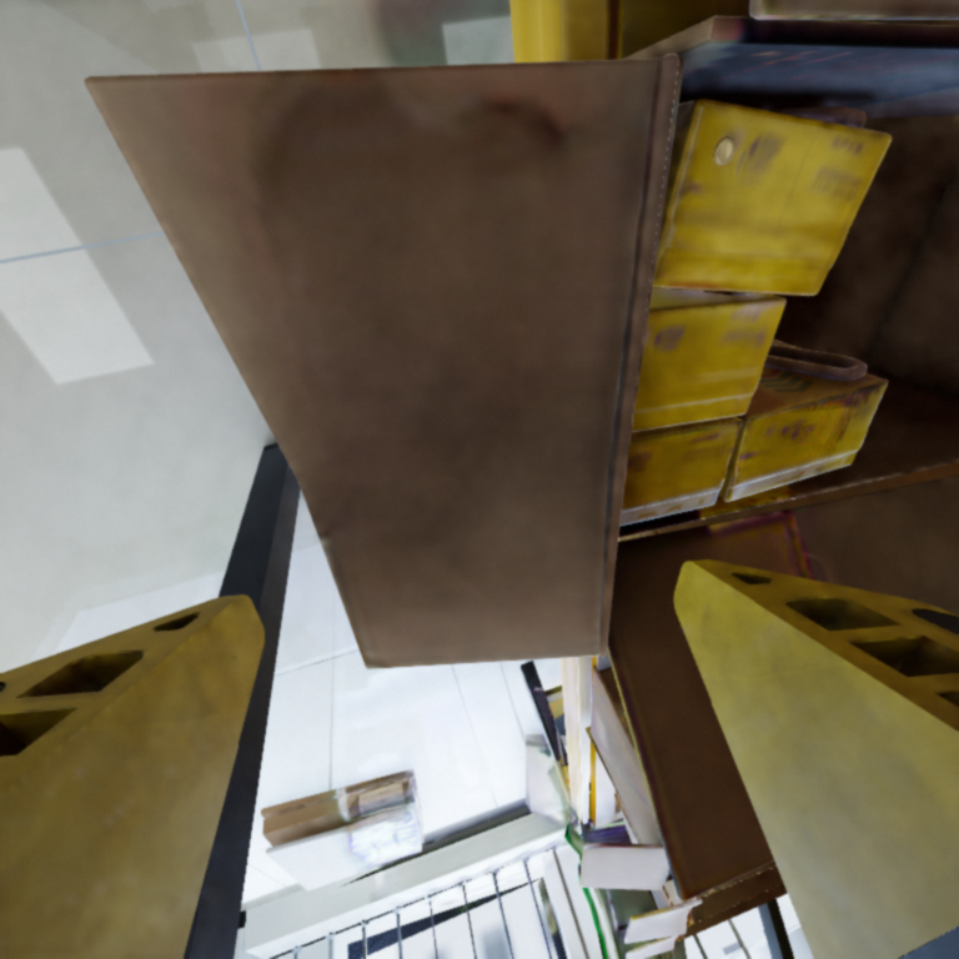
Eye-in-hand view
In which lateral direction, left or right, does the spot at (370, 368) sit relative to the gripper?

left

Tell me the sideways offset of the spot at (644, 187) relative to the end effector. Report lengths in meters. Use signs: + is right.

0.034

Along the approach vector, what's the offset from the TCP to the spot at (522, 628)? Report lengths in meters.

0.018

Test item: indicate whether the spot at (522, 628) is located left or right of the gripper.

right

